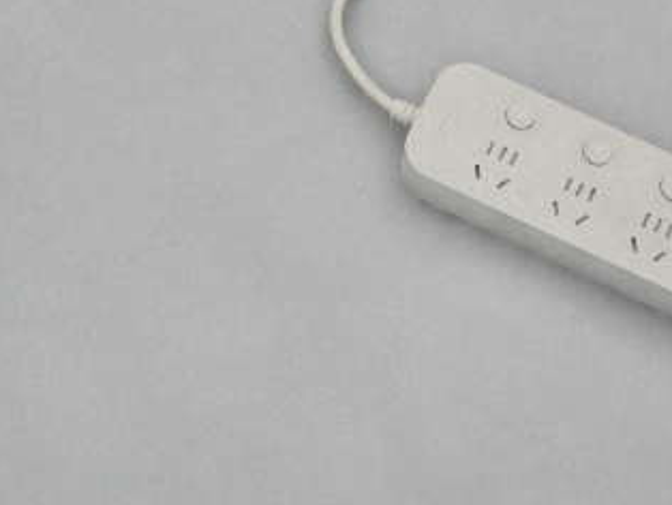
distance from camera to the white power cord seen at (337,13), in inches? Depth: 23.1 in.
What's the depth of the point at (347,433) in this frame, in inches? Somewhere near 20.7 in.
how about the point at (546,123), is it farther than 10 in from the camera yes
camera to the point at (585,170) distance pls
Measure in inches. I'd say 21.2 in.
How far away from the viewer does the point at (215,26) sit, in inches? It's 23.7 in away.
